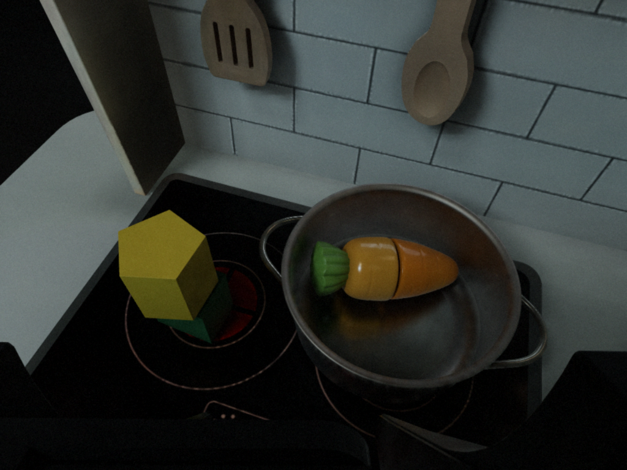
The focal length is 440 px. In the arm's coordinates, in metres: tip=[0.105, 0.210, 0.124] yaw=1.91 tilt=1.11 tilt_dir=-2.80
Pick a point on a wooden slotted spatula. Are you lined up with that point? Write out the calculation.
Wooden slotted spatula: pixel (225, 37)
Going straight down, the gripper lands at: (296, 465)
Error right in the image ~ -0.043 m
Error up in the image ~ 0.199 m
Image right, in the arm's axes = (cos(yaw), sin(yaw)) = (cos(1.91), sin(1.91)) = (-0.333, 0.943)
Image up, in the arm's axes = (-sin(yaw), cos(yaw)) = (-0.943, -0.333)
Move = error right * image right + error up * image up = -0.043 * (-0.333, 0.943) + 0.199 * (-0.943, -0.333) = (-0.173, -0.107) m
Target = tip + move = (0.105, 0.210) + (-0.173, -0.107) = (-0.068, 0.103) m
Length of the move = sqrt((-0.173)**2 + (-0.107)**2) = 0.203 m
Lined up (within 0.02 m)? 0.203 >= 0.02, so no
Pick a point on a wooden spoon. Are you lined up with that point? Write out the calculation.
Wooden spoon: pixel (441, 90)
Going straight down, the gripper lands at: (296, 465)
Error right in the image ~ 0.075 m
Error up in the image ~ 0.163 m
Image right, in the arm's axes = (cos(yaw), sin(yaw)) = (cos(1.91), sin(1.91)) = (-0.333, 0.943)
Image up, in the arm's axes = (-sin(yaw), cos(yaw)) = (-0.943, -0.333)
Move = error right * image right + error up * image up = 0.075 * (-0.333, 0.943) + 0.163 * (-0.943, -0.333) = (-0.179, 0.016) m
Target = tip + move = (0.105, 0.210) + (-0.179, 0.016) = (-0.074, 0.226) m
Length of the move = sqrt((-0.179)**2 + 0.016**2) = 0.180 m
Lined up (within 0.02 m)? 0.180 >= 0.02, so no
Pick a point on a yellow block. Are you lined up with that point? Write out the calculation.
Yellow block: pixel (160, 262)
Going straight down, the gripper lands at: (296, 465)
Error right in the image ~ -0.061 m
Error up in the image ~ 0.068 m
Image right, in the arm's axes = (cos(yaw), sin(yaw)) = (cos(1.91), sin(1.91)) = (-0.333, 0.943)
Image up, in the arm's axes = (-sin(yaw), cos(yaw)) = (-0.943, -0.333)
Move = error right * image right + error up * image up = -0.061 * (-0.333, 0.943) + 0.068 * (-0.943, -0.333) = (-0.044, -0.080) m
Target = tip + move = (0.105, 0.210) + (-0.044, -0.080) = (0.061, 0.130) m
Length of the move = sqrt((-0.044)**2 + (-0.080)**2) = 0.091 m
Lined up (within 0.02 m)? 0.091 >= 0.02, so no
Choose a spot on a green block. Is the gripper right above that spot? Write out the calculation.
Green block: pixel (201, 324)
Going straight down, the gripper lands at: (296, 465)
Error right in the image ~ -0.052 m
Error up in the image ~ 0.064 m
Image right, in the arm's axes = (cos(yaw), sin(yaw)) = (cos(1.91), sin(1.91)) = (-0.333, 0.943)
Image up, in the arm's axes = (-sin(yaw), cos(yaw)) = (-0.943, -0.333)
Move = error right * image right + error up * image up = -0.052 * (-0.333, 0.943) + 0.064 * (-0.943, -0.333) = (-0.043, -0.070) m
Target = tip + move = (0.105, 0.210) + (-0.043, -0.070) = (0.062, 0.140) m
Length of the move = sqrt((-0.043)**2 + (-0.070)**2) = 0.082 m
Lined up (within 0.02 m)? 0.082 >= 0.02, so no
